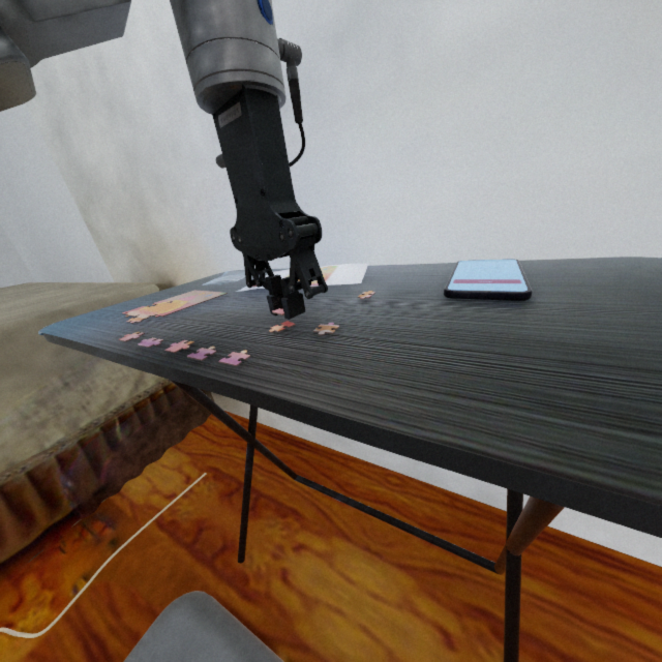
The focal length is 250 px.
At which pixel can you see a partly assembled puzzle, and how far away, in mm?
(167, 303), 413 mm

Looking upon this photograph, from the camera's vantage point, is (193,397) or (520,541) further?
(193,397)

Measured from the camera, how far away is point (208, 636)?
1.252ft

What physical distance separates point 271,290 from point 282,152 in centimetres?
10.1

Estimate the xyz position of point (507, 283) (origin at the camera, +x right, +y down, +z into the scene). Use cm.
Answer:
(18.7, -5.0, 26.5)

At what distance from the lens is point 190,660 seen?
0.36m

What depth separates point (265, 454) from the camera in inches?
27.31

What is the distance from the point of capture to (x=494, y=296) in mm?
249

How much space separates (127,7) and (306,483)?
3.293 feet

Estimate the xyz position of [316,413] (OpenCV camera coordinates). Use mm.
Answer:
(-9, 47, 144)

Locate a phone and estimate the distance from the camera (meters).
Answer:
(500, 277), 0.287 meters

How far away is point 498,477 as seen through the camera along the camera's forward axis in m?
0.10

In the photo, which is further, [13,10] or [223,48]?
[223,48]

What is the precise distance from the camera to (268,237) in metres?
0.18

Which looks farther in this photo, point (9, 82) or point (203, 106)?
point (203, 106)

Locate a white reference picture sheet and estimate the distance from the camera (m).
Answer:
[353, 274], 0.435 m

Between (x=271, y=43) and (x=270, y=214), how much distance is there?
9.0 cm

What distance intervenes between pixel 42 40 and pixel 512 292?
1.109 feet

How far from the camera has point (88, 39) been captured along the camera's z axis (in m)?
0.12

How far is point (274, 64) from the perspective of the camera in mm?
148
